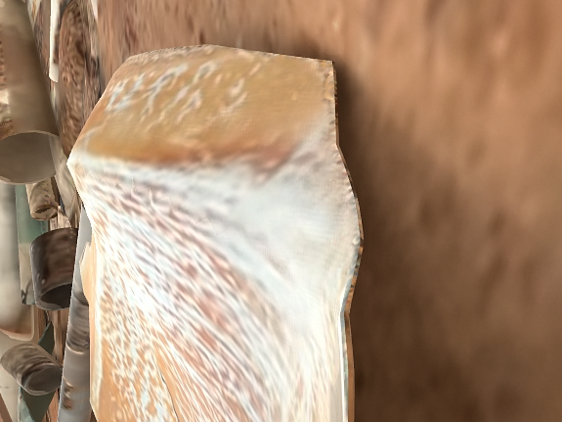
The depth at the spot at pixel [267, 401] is 18.3 cm.
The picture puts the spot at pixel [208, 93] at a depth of 21.2 cm.
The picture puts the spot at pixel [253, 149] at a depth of 18.9 cm.
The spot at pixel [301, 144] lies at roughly 17.7 cm from the camera.
